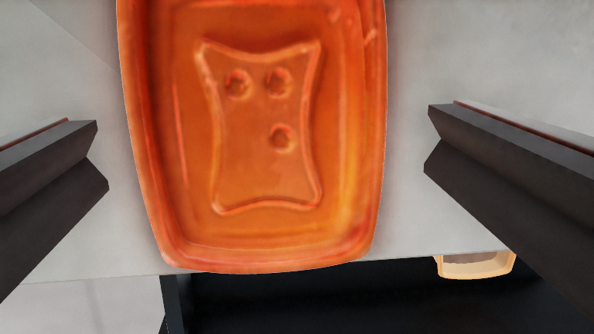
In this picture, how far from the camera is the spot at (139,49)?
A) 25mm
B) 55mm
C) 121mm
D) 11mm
C) 121mm
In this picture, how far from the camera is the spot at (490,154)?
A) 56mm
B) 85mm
B) 85mm
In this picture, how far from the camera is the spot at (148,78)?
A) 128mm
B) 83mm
A) 128mm
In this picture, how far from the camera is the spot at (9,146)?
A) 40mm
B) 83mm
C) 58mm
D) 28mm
B) 83mm
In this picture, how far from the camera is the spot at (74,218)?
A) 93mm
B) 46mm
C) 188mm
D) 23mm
A) 93mm
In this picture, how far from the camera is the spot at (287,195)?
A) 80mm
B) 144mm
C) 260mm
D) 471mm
B) 144mm
